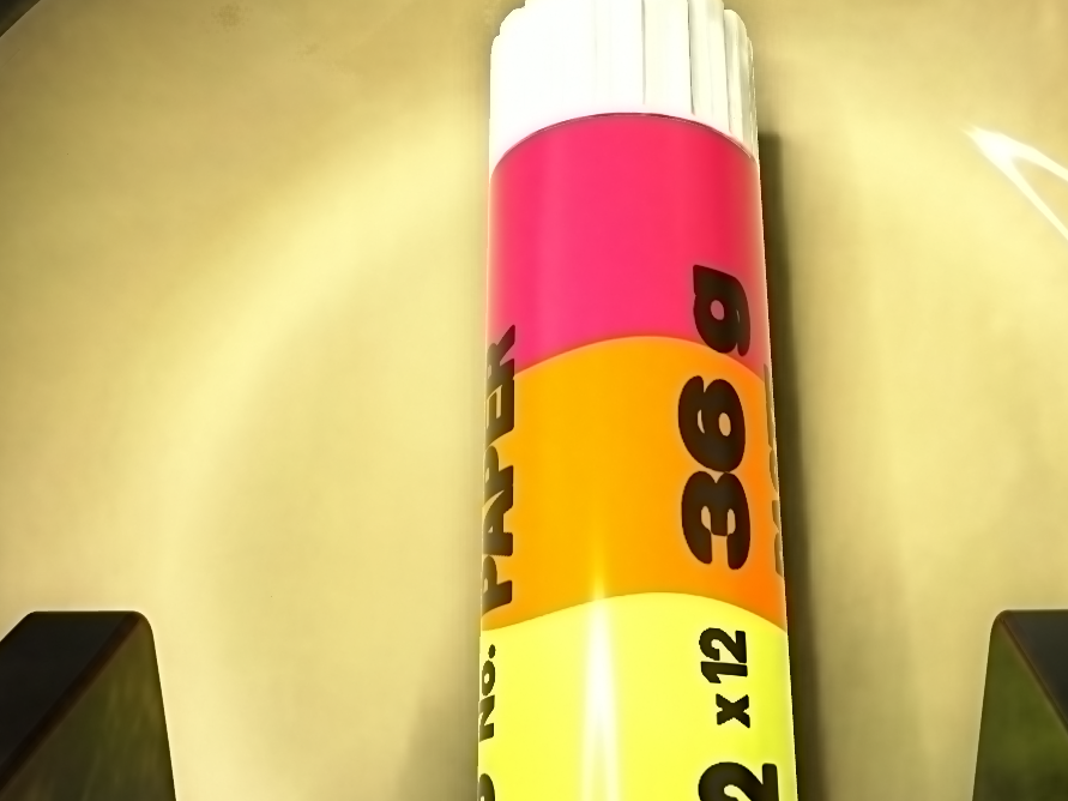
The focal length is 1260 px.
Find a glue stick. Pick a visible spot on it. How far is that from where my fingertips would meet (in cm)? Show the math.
Where the fingertips would meet: pixel (579, 718), depth ≈ 8.6 cm
Glue stick: pixel (604, 474), depth ≈ 11.0 cm
Ahead = object depth - fingertip depth = 11.0 - 8.6 = 2.4 cm
Right of the fingertips ≈ 0.1 cm
Down from the fingertips ≈ -1.6 cm
Distance = sqrt(ahead^2 + right^2 + down^2) = sqrt(2.4^2 + 0.1^2 + (-1.6)^2) = 2.9 cm
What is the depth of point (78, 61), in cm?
13.5
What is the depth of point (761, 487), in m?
0.12
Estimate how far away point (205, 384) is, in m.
0.14
